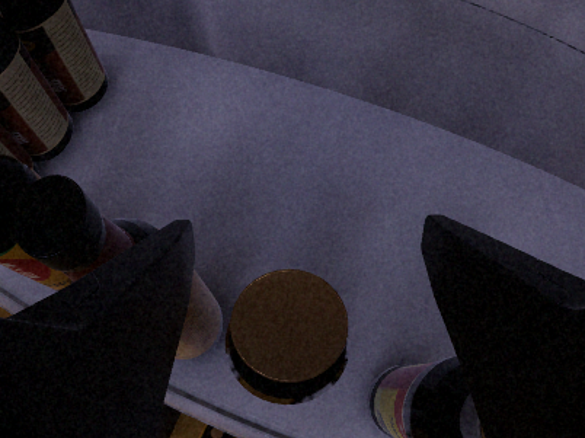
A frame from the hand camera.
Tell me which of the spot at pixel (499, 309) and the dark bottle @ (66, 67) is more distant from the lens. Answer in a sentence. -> I'd go with the dark bottle @ (66, 67).
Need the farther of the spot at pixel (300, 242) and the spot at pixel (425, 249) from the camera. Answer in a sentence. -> The more distant is the spot at pixel (300, 242).
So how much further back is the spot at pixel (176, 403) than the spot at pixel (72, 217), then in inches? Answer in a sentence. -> It's 8.3 inches deeper.
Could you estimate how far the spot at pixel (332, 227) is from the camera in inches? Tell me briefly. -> 15.7 inches from the camera.
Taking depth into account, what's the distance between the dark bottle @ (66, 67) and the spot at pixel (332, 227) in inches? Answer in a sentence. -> I'd say 12.3 inches.
